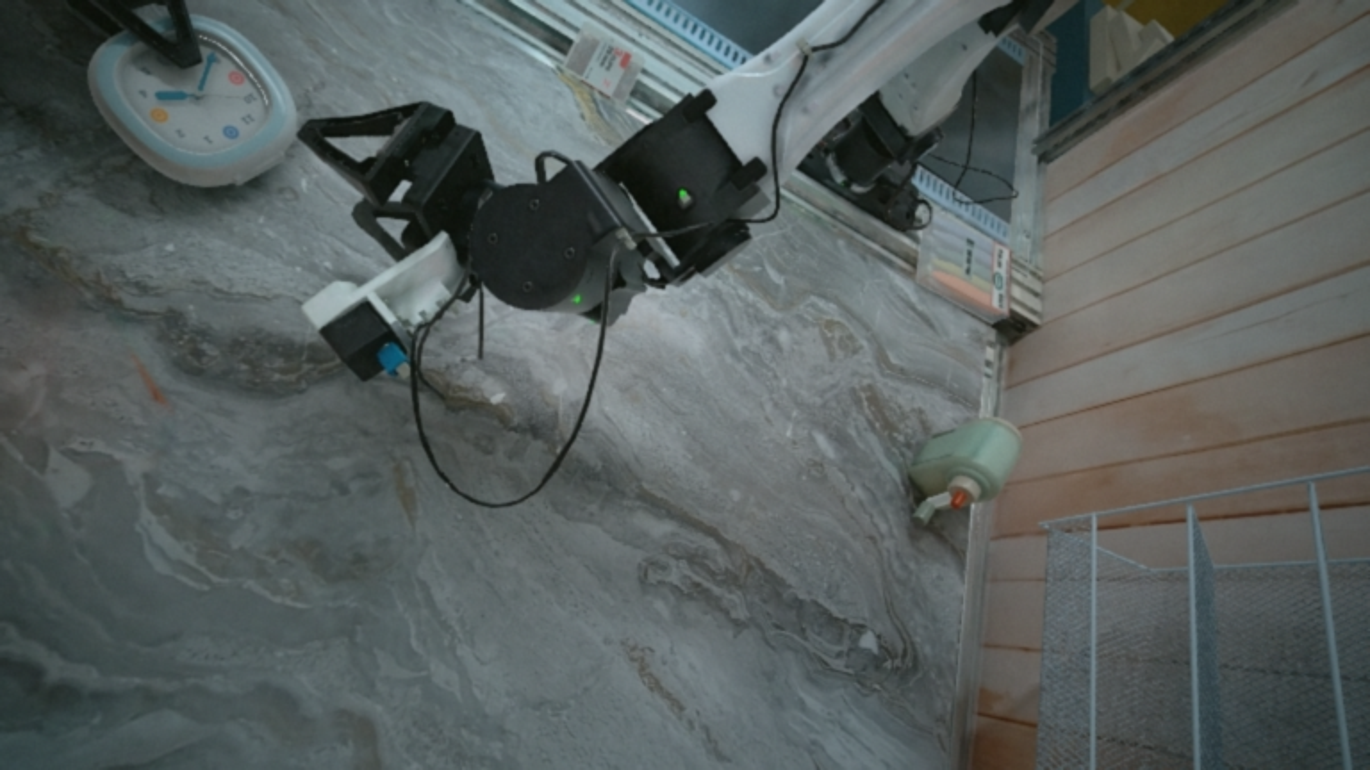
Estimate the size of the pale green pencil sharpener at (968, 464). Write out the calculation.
Actual size ≈ 10.5 cm
Endpoints: (913, 485), (1021, 445)
Size in pixels = √((1021 − 913)² + (485 − 445)²) = 115 px
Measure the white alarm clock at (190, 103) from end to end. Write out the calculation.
Actual size ≈ 10.5 cm
Endpoints: (139, 155), (251, 43)
Size in pixels = √((251 − 139)² + (155 − 43)²) = 158 px
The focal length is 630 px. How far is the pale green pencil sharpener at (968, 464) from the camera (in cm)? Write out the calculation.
Distance from the camera = focal length × actual size / size in pixels = 630 × 10.5 / 115 = 57.5 cm
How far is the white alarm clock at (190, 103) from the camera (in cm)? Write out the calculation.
Distance from the camera = focal length × actual size / size in pixels = 630 × 10.5 / 158 = 41.9 cm
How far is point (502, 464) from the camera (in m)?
0.478
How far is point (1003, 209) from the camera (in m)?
0.847
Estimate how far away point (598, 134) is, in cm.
61.0
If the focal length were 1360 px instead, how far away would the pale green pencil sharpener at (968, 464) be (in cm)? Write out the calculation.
Distance from the camera = focal length × actual size / size in pixels = 1360 × 10.5 / 115 = 124.2 cm
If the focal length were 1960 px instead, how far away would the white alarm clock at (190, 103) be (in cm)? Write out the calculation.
Distance from the camera = focal length × actual size / size in pixels = 1960 × 10.5 / 158 = 130.3 cm
